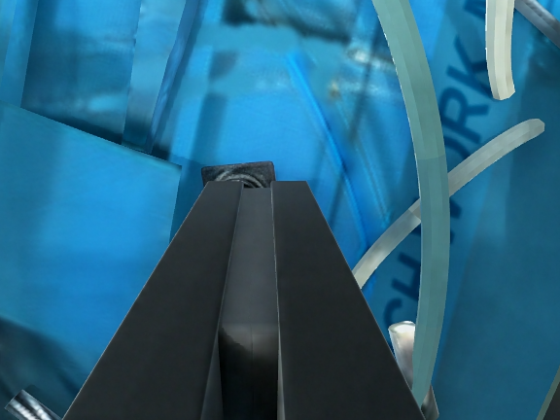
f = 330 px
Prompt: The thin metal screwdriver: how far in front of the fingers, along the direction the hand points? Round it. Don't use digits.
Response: Three centimetres.

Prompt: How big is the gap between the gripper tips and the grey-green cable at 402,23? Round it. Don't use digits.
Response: Five centimetres.

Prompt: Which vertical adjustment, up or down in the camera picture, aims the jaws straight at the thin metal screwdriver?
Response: Up.

